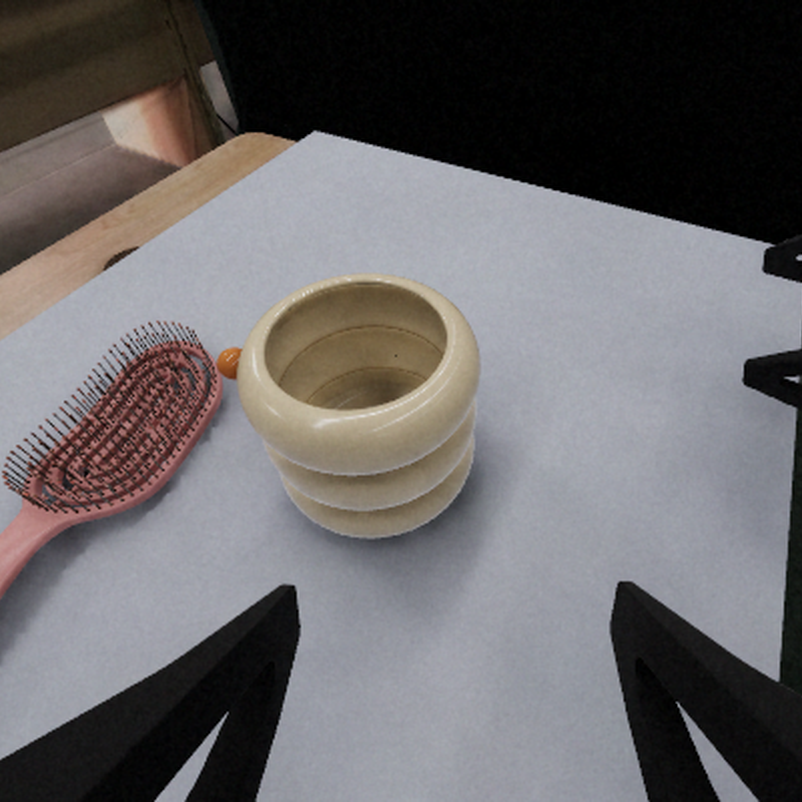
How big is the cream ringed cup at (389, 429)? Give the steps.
Actual span ≈ 12.4 cm
Opposite edges: (308, 284), (438, 515)
Apparent span = √((438 - 308)² + (515 - 284)²) = 265 px
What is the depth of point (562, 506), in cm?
26.4
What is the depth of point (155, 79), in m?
1.427
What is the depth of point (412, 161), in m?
0.497
